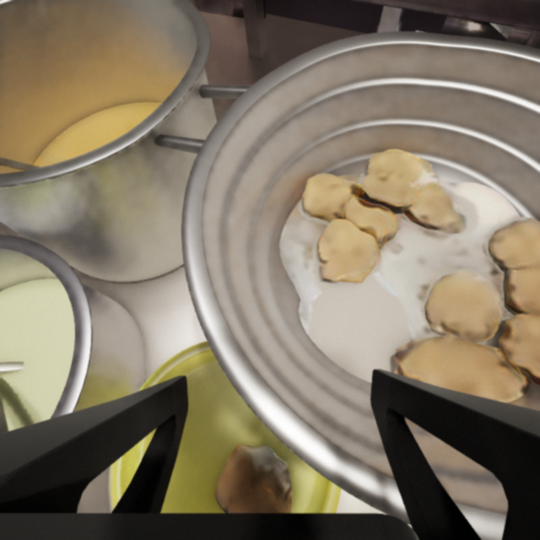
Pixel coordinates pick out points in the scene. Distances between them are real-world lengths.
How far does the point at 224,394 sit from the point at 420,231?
28.9cm

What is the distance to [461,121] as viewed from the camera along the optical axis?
0.295m

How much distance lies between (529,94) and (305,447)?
33.2 cm

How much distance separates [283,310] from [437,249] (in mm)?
158

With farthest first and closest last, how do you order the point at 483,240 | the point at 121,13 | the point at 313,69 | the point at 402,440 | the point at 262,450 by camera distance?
the point at 121,13, the point at 262,450, the point at 483,240, the point at 313,69, the point at 402,440

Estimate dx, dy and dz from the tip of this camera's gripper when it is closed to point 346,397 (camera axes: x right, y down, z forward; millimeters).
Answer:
(48, 42, 92)

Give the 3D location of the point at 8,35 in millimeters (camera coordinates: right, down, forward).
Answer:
(-326, -292, 382)

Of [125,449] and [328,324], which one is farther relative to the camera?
[328,324]

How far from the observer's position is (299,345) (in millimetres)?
243

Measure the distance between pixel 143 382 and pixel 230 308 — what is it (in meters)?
0.266

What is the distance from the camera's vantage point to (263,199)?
278 mm

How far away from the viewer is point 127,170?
0.920 ft

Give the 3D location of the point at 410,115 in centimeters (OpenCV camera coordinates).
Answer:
(13.9, -15.3, 30.4)

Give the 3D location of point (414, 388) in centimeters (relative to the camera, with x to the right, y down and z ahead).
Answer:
(3.8, 3.1, 8.1)

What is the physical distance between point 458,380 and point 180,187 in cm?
31.5

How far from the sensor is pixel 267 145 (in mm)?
269

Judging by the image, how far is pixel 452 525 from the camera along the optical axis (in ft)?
0.248

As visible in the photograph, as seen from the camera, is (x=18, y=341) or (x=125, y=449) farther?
(x=18, y=341)

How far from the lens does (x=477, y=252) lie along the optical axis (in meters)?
0.282

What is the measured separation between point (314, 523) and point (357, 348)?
0.229 m

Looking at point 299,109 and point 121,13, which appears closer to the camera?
point 299,109

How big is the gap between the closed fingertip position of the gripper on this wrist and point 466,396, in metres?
0.062

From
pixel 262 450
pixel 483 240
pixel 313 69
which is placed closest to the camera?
pixel 313 69

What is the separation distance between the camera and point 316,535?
0.033 metres

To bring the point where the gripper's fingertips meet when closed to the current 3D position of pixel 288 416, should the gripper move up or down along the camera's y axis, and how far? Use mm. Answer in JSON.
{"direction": "down", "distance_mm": 25}

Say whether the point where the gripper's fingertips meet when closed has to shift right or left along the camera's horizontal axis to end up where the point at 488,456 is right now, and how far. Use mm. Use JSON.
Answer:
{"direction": "right", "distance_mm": 36}

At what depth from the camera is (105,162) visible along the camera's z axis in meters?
0.263
